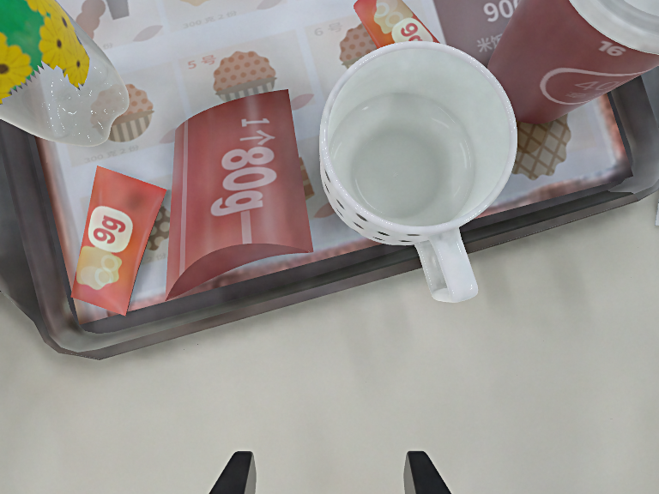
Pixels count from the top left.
In terms of depth, which comes first from the camera: the white polka dot mug @ (382, 175) or the red cardboard box @ (211, 206)?
Answer:
the red cardboard box
In terms of depth, which comes first from the camera: the point at (569, 49) or the point at (52, 245)?
Answer:
the point at (569, 49)
In terms of depth, which comes first from the camera: the point at (436, 478) or the point at (16, 224)?
Answer:
the point at (436, 478)
What's the distance from my viewpoint to the red condiment packet @ (117, 196)? Round it. Spell it out.
Answer:
eleven inches
How far from the camera would you say the dark grey tray @ (45, 296) is? Round it. Spell it out.
Answer:
eleven inches
